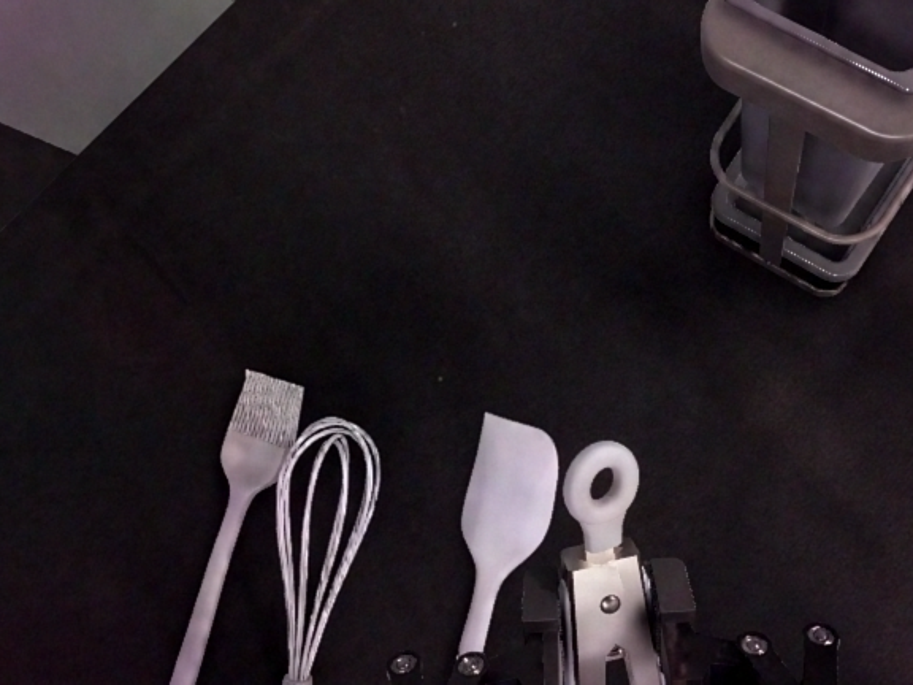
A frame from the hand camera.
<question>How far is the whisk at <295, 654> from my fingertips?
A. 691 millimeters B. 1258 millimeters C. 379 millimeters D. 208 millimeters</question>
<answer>D</answer>
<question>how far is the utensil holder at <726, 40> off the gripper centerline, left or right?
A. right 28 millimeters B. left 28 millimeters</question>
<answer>A</answer>
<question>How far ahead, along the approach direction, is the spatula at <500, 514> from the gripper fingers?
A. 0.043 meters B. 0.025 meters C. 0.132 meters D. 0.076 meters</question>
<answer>C</answer>
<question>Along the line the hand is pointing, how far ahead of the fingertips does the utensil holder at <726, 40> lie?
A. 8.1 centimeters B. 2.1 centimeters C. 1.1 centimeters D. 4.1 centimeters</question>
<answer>D</answer>
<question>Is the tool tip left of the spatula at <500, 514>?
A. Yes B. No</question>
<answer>B</answer>
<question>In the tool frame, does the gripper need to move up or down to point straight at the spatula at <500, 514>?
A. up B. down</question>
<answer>B</answer>
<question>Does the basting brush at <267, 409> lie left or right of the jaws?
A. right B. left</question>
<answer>B</answer>
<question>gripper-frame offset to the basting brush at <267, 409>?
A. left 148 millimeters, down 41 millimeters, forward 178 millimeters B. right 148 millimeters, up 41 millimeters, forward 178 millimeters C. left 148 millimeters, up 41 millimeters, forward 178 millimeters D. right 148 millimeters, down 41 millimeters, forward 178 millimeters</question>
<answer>A</answer>
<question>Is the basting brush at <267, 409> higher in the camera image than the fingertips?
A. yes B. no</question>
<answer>A</answer>
